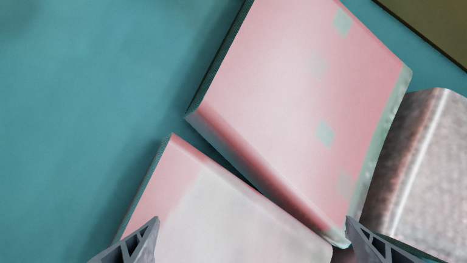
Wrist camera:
To grasp point <465, 168>, the jaws have to slide right.
The horizontal offset in the image from the tool tip to point <135, 14> is 8.7 centimetres to the left.
Point <165, 111> is located 15.5 centimetres from the end effector's fingertips.
In the pointing direction, the distance still to close between the jaws and point <465, 168> is 11.1 centimetres.
In the gripper frame, the vertical correction needed to align with point <135, 14> is 7.4 centimetres up.
